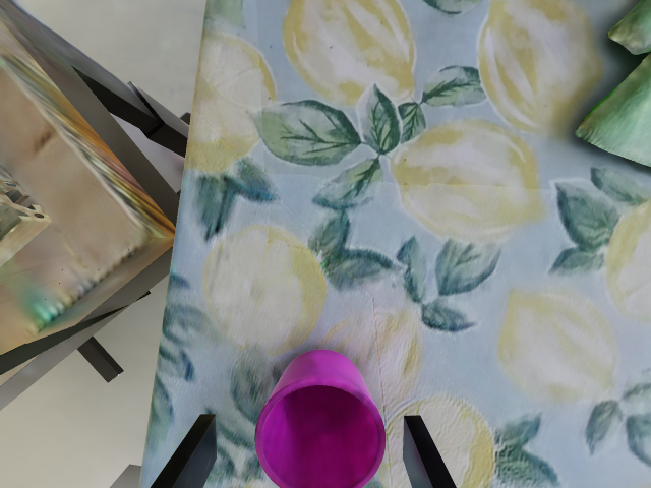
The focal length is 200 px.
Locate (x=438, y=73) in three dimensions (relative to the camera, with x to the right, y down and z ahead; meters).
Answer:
(0.064, -0.096, 0.113)

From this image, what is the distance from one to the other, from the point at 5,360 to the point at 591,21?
0.42m

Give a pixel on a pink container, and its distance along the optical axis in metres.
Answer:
(340,444), 0.109 metres

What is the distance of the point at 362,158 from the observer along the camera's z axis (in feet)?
0.38

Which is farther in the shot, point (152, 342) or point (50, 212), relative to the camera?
point (152, 342)

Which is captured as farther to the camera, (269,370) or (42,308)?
(42,308)

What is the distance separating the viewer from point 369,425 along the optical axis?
101 millimetres

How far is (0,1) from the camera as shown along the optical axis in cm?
18.9

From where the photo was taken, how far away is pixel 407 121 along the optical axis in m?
0.12

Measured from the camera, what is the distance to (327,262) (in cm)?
12.1

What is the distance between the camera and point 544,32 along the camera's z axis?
11.1cm

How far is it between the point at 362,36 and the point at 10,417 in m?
1.99

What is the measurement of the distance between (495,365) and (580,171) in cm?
12.4

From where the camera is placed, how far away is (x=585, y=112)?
0.11m

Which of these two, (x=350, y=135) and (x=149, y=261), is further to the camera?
(x=149, y=261)

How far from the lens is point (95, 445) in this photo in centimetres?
96.2

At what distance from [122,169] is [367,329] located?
0.23 metres

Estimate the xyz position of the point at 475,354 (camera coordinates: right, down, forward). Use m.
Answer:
(0.092, 0.068, 0.123)
